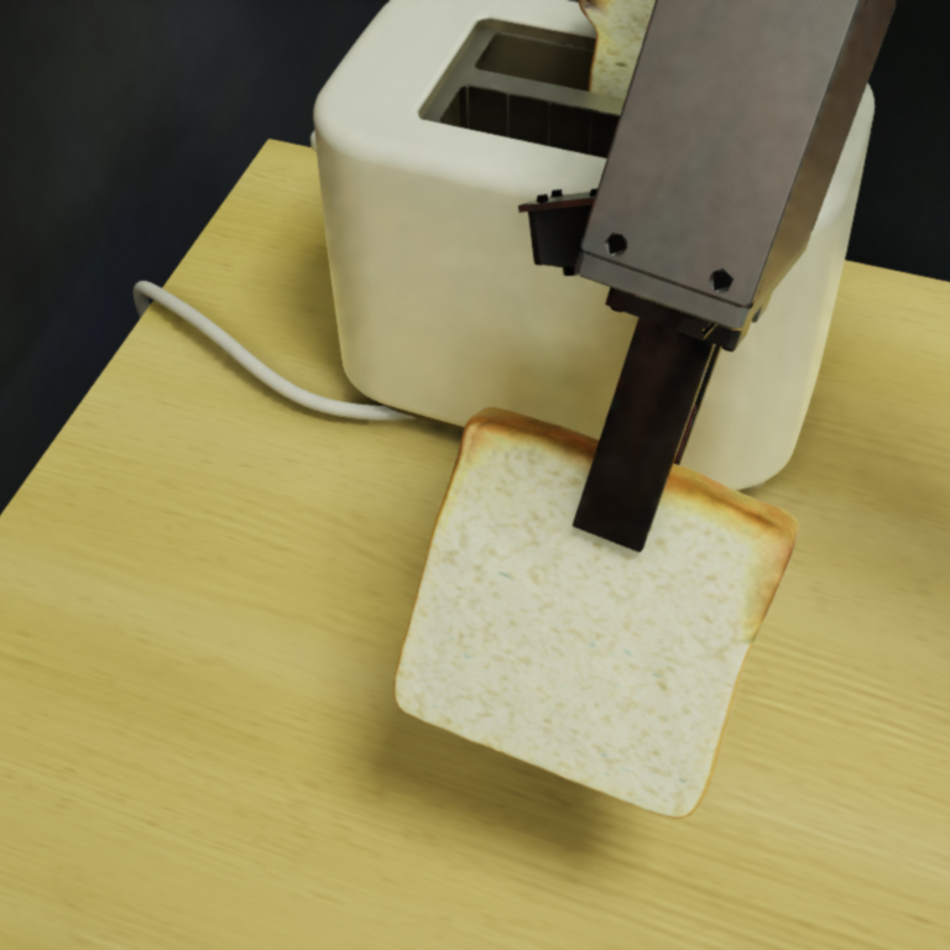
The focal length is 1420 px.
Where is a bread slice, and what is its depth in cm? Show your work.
Pixel: (661, 676)
Opposite edges: (426, 554), (744, 666)
Apparent size = sqrt((744 - 426)^2 + (666 - 554)^2) = 337 px
True size ≈ 10.6 cm
Depth = focal length * true size / apparent size = 1420 * 10.6 / 337 = 44.7 cm
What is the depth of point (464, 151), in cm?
56.1
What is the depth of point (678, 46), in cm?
32.4
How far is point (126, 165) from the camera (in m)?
0.782
